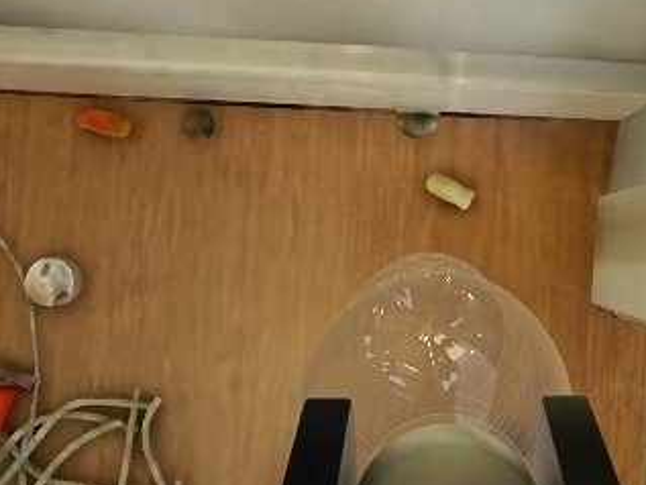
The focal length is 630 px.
How far away from the viewer does the off-white disc at (45,288) sit in inches? Answer in a sentence.
Answer: From the viewpoint of this photo, the off-white disc at (45,288) is 14 inches away.
Tell me if point (102,402) is nearer to the camera than 8 inches. (yes/no)
Answer: no
Please estimate how far point (384,174) lies from the off-white disc at (45,288). Give it in inches. Answer in a sentence.
Answer: The distance separating point (384,174) and the off-white disc at (45,288) is roughly 7 inches.
Distance, point (102,402) to point (162,37) in inches? Answer in a sentence.
Answer: The Euclidean distance from point (102,402) to point (162,37) measures 7 inches.
In three-dimensional space, how far apart are point (618,422) and point (581,386) in inches? Answer in a sentence.
Answer: Taking depth into account, point (618,422) and point (581,386) are 1 inch apart.
